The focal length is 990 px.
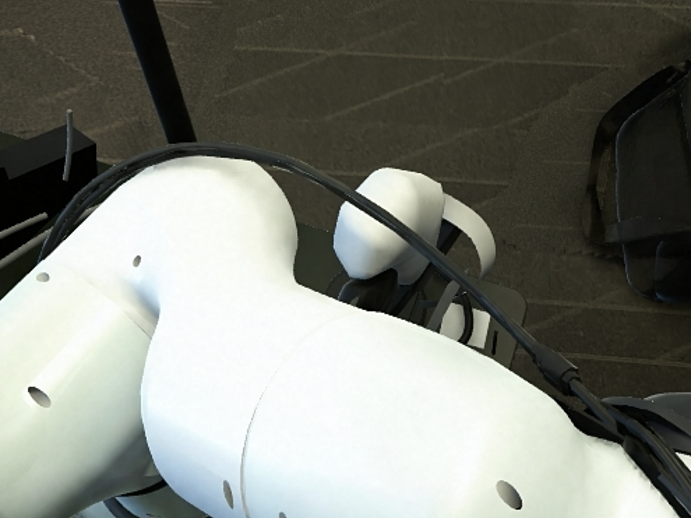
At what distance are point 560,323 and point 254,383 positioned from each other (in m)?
1.54

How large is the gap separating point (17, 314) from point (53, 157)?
0.57m

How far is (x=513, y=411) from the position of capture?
13.78 inches

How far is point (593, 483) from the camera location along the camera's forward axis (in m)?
0.37

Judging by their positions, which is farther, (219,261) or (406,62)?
(406,62)

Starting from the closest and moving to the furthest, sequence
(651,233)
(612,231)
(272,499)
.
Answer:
1. (272,499)
2. (651,233)
3. (612,231)

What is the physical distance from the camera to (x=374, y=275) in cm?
76.0

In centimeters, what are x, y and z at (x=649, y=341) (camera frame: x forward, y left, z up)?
(183.5, -56.5, -15.3)

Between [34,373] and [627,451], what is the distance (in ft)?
0.94

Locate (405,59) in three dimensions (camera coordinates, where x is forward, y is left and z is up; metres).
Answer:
(2.248, -0.137, 0.455)

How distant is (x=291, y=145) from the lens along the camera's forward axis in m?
2.15

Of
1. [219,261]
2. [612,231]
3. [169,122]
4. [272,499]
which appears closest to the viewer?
[272,499]

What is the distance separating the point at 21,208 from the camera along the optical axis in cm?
103.4

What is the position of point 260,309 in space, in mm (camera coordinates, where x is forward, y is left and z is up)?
(431, 37, -22)

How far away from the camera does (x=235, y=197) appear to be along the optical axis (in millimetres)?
544

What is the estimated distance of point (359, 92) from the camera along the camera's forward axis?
220.7 centimetres

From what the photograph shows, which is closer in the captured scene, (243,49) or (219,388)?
(219,388)

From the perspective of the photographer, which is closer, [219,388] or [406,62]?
[219,388]

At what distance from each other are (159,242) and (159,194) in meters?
0.04

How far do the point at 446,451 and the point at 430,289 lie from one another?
0.67m

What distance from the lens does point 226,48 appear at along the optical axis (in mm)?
2311

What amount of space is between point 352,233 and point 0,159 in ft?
1.53

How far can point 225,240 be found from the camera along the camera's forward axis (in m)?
0.50
